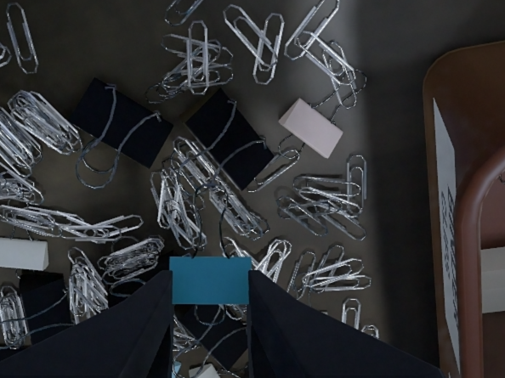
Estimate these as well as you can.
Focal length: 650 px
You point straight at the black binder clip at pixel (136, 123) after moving 1 inch left and 1 inch up.
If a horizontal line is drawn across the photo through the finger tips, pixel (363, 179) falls above it.
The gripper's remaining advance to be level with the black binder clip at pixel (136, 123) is 3 inches.
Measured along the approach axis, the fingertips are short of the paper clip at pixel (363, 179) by 3 inches.
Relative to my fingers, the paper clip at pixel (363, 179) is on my right.
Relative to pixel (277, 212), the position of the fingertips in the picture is lower.
